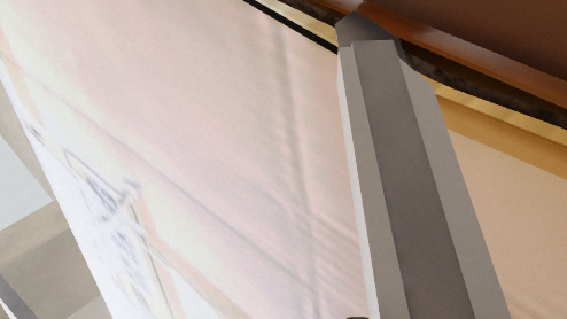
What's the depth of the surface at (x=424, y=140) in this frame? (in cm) 11.4 cm
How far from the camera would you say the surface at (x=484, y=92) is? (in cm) 13.2 cm
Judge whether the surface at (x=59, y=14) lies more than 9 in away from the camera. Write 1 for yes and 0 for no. 1
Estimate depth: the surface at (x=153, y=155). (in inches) 11.9 in
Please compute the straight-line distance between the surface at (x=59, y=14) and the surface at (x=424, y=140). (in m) 0.226 m
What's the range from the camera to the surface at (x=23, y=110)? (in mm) 445 mm
